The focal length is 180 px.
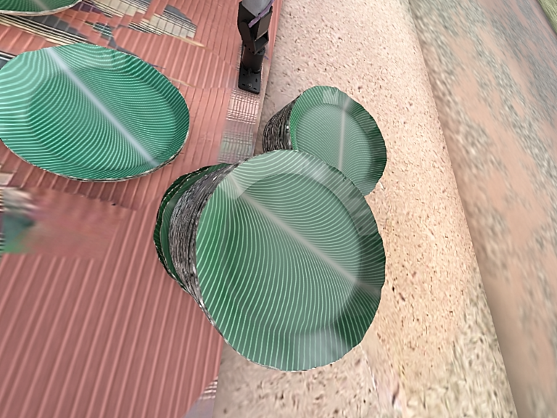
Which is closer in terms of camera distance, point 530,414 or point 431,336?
point 431,336

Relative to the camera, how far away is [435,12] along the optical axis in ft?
4.698

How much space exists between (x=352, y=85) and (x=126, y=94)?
812mm

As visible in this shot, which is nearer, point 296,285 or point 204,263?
point 204,263

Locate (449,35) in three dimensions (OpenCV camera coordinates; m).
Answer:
(1.334, -1.351, 1.416)

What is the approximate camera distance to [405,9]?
1226 mm

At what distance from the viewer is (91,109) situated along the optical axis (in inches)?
15.40

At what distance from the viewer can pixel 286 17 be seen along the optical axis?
73.8 cm

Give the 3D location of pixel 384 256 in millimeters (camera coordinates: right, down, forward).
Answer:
(193, 86, 329)

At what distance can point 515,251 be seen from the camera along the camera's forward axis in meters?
0.954

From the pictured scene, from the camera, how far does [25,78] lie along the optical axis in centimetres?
35.4

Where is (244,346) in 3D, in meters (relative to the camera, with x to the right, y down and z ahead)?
(-0.041, 0.162, 0.214)

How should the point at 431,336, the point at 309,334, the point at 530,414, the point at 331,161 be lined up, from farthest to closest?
the point at 530,414
the point at 431,336
the point at 331,161
the point at 309,334

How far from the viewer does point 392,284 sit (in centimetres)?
59.8

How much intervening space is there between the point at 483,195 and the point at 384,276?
114.8 centimetres

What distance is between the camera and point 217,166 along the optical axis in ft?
1.404

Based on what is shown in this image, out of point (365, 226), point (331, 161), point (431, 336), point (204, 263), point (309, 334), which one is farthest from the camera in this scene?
point (431, 336)

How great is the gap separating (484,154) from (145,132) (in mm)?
1722

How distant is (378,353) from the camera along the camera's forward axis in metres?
0.518

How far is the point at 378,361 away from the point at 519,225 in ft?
4.200

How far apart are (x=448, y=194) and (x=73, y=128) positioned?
1.318m

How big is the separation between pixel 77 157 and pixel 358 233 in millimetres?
577

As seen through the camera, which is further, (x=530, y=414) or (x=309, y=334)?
(x=530, y=414)
